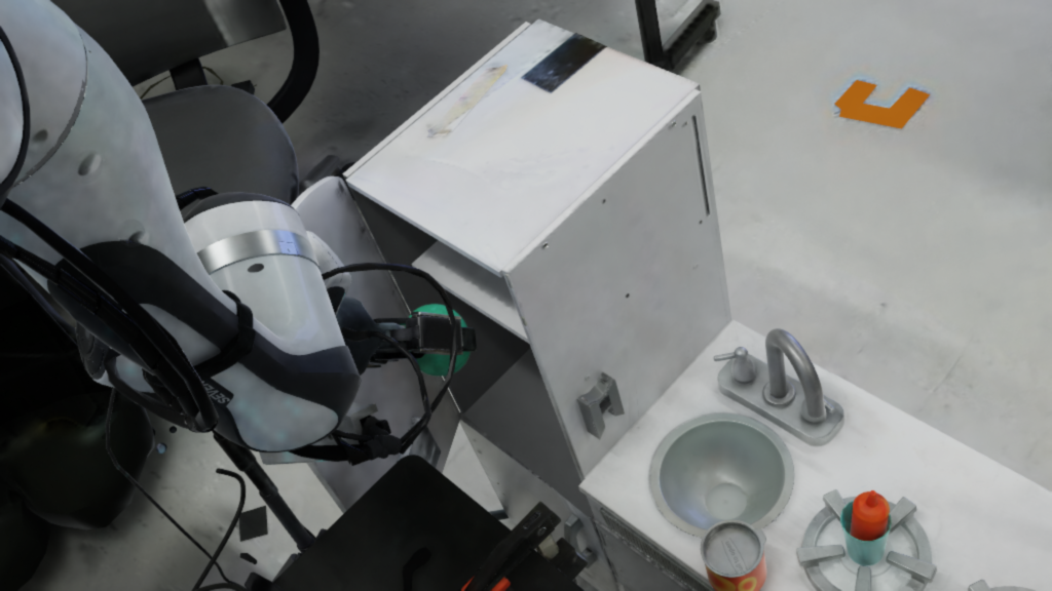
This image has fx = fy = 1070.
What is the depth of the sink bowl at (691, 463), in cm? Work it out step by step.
Physical size ≈ 16.5 cm
Edges: (650, 485), (793, 463)
Size in pixels = √((793 − 650)² + (485 − 463)²) = 145 px
Distance = focal length × physical size / size in pixels = 1070 × 16.5 / 145 = 121.8 cm
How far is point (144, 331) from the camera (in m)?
0.50
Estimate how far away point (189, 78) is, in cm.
202.3
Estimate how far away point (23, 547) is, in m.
1.83
